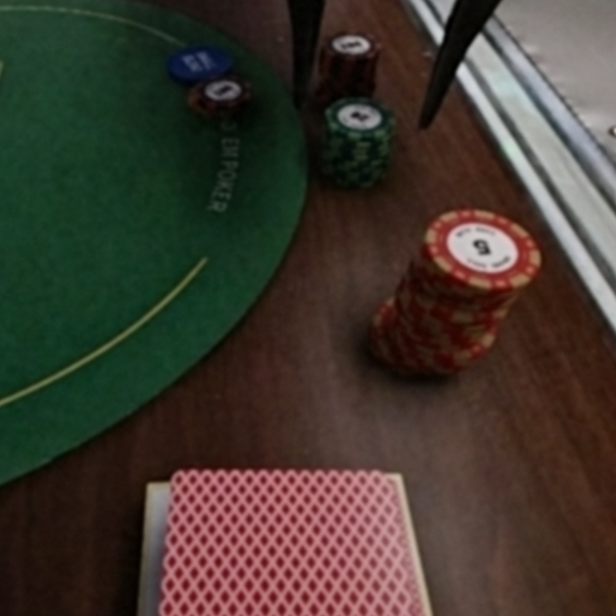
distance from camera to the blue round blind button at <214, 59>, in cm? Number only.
35.5
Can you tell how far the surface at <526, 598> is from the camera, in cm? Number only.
14.6
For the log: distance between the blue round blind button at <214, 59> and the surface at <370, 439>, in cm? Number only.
31.1
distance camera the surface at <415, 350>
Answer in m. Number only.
0.185
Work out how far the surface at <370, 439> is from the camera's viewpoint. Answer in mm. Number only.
178
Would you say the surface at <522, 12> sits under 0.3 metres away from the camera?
no
